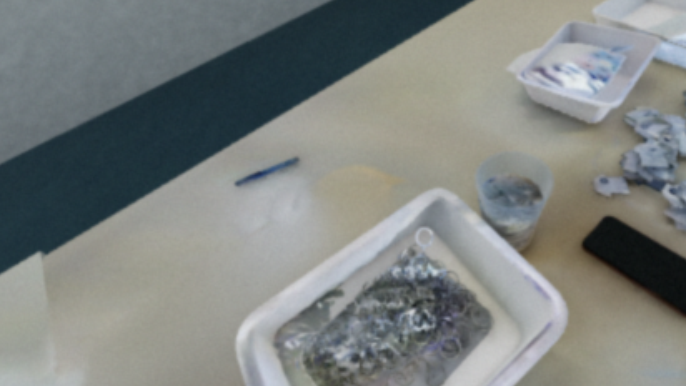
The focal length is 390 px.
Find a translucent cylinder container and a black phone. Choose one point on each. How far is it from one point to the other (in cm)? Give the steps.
Translucent cylinder container: pixel (516, 197), depth: about 52.9 cm
Black phone: pixel (650, 272), depth: about 50.9 cm
Difference across the image: about 19.3 cm
Depth difference = 52.9 - 50.9 = 2.0 cm
Total distance = sqrt(difference across the image^2 + depth difference^2) = sqrt(19.3^2 + 2.0^2) = 19.4 cm
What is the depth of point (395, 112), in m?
0.84
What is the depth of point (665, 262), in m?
0.52
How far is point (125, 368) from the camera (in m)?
0.54
